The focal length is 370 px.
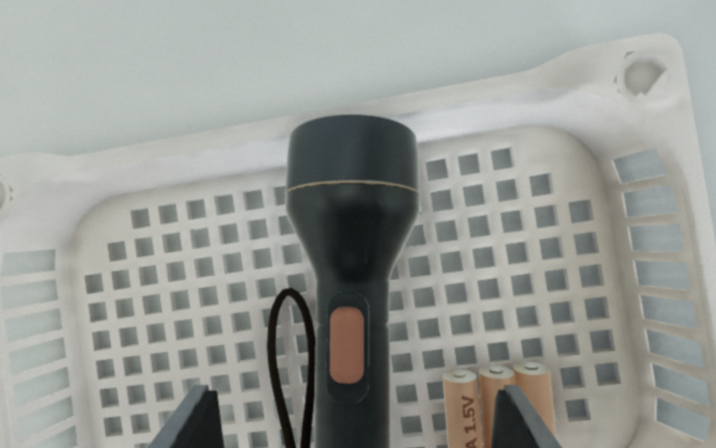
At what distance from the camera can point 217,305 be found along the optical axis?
174 millimetres

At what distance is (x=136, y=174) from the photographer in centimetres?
15.9

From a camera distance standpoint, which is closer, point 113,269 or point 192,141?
point 192,141

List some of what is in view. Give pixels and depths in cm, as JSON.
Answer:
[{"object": "white tray", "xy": [639, 108], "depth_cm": 12.7}, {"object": "orange battery", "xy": [466, 436], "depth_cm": 14.7}, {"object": "black flashlight", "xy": [345, 245], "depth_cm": 12.0}]

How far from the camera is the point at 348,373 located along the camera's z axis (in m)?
0.116

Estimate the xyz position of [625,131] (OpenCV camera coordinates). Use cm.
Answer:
(9.9, -3.4, 13.6)

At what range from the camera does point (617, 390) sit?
0.153m

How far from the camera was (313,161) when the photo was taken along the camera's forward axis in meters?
0.120

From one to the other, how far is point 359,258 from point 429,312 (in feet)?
0.193

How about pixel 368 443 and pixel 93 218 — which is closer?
pixel 368 443

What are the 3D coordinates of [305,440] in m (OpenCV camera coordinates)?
(-0.020, 0.083, 0.140)

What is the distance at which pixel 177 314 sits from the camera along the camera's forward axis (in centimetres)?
17.6

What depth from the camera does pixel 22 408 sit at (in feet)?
0.518

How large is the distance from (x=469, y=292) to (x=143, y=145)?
5.81 inches

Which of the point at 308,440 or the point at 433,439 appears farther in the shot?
the point at 433,439

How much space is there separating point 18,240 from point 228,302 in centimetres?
9.3

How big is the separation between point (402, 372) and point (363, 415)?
5.1 centimetres

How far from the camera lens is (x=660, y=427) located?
0.143m
